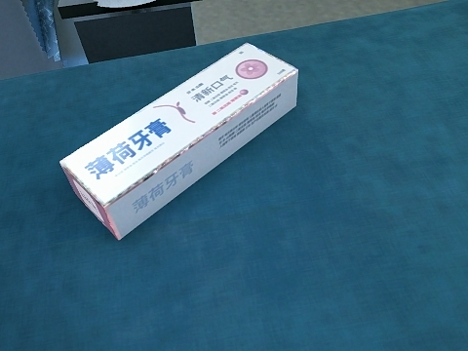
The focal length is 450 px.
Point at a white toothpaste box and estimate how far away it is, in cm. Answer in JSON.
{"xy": [136, 179], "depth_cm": 31.0}
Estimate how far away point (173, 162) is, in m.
0.322
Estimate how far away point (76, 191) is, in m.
0.346
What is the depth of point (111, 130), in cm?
34.5
